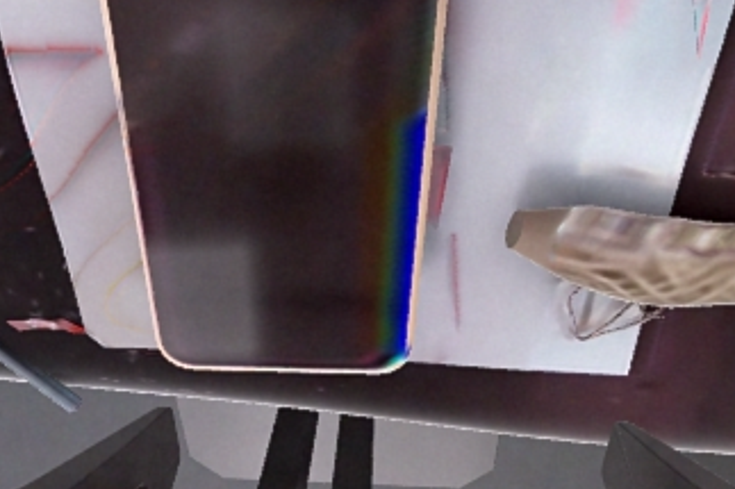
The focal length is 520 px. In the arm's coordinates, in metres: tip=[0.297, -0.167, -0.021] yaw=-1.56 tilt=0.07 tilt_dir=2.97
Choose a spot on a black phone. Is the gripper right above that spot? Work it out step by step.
Black phone: pixel (242, 57)
Going straight down, the gripper lands at: (390, 301)
Offset right in the picture ≈ -0.035 m
Offset up in the picture ≈ 0.066 m
Picture right, in the arm's axes = (cos(yaw), sin(yaw)) = (cos(-1.56), sin(-1.56)) = (0.011, -1.000)
Picture up, in the arm's axes = (-sin(yaw), cos(yaw)) = (1.000, 0.011)
Move = offset right × picture right + offset up × picture up = -0.035 × (0.011, -1.000) + 0.066 × (1.000, 0.011) = (0.066, 0.036) m
Target = tip + move = (0.297, -0.167) + (0.066, 0.036) = (0.363, -0.131) m
Distance to move = √(0.066² + 0.036²) = 0.075 m
Lined up (within 0.02 m)? 0.075 ≥ 0.02, so no
